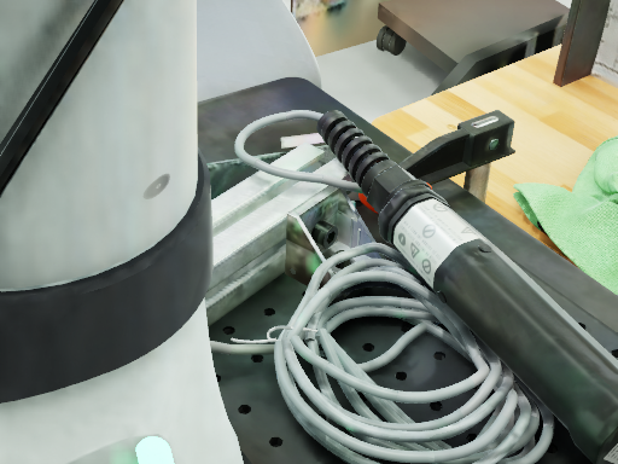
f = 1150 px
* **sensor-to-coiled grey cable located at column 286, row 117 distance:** 26.2 in
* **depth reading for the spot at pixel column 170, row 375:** 14.1 in
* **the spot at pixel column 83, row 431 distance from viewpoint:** 13.4 in
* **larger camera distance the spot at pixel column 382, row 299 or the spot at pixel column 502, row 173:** the spot at pixel column 502, row 173
